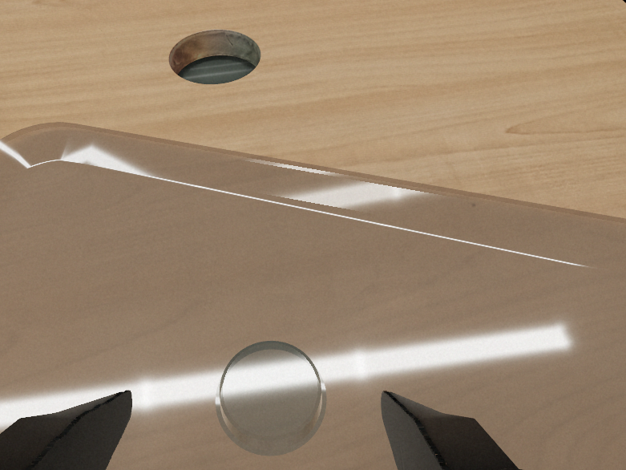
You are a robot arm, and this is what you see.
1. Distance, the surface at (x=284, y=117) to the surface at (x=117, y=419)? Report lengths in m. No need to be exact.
0.16 meters.
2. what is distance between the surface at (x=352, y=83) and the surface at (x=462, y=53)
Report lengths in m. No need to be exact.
0.07 meters.
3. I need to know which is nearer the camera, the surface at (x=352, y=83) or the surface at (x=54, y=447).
The surface at (x=54, y=447).
